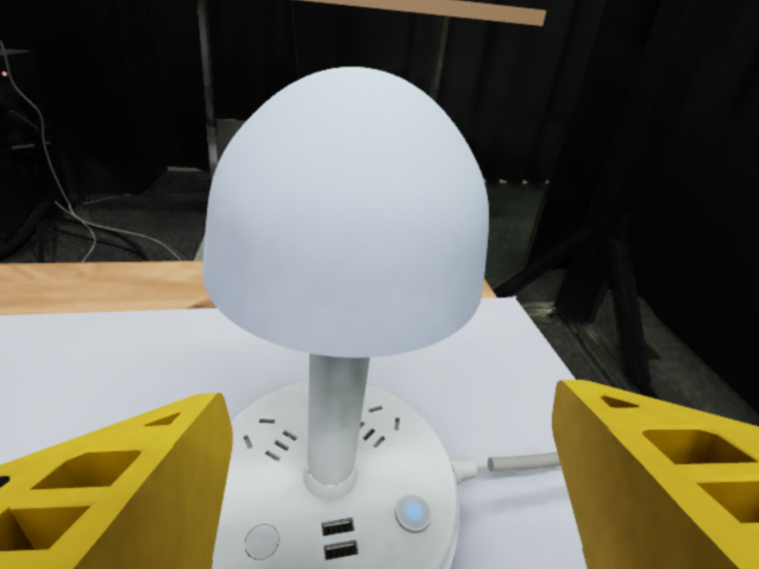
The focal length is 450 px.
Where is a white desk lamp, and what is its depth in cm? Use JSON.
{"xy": [352, 187], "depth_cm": 10.0}
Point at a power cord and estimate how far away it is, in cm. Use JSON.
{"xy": [543, 458], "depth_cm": 22.7}
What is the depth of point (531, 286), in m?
1.51
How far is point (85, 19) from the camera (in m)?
1.49
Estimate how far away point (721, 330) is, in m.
1.19
